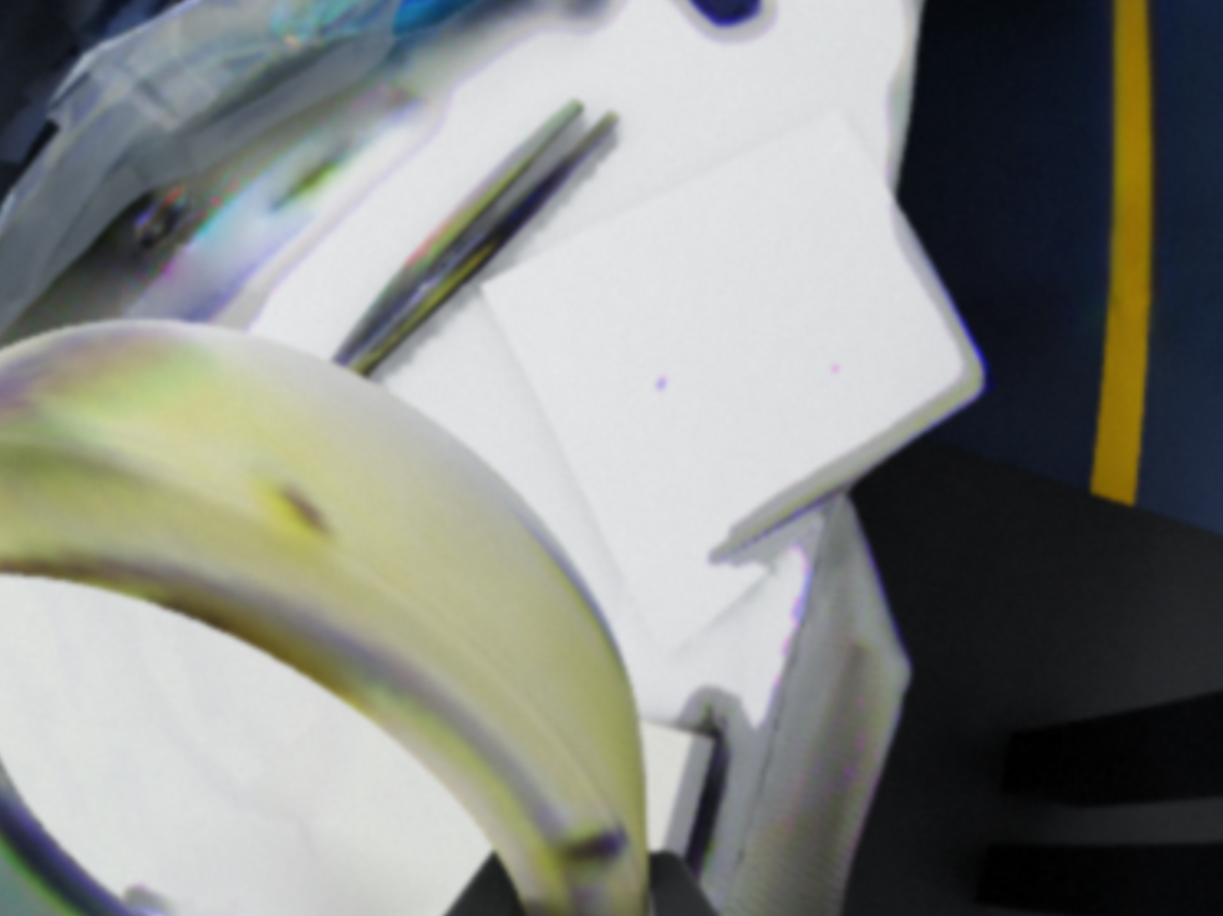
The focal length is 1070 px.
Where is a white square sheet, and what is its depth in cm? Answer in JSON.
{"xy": [736, 288], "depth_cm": 30.3}
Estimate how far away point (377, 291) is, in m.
0.291
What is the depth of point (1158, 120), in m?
1.427
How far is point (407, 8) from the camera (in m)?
0.315
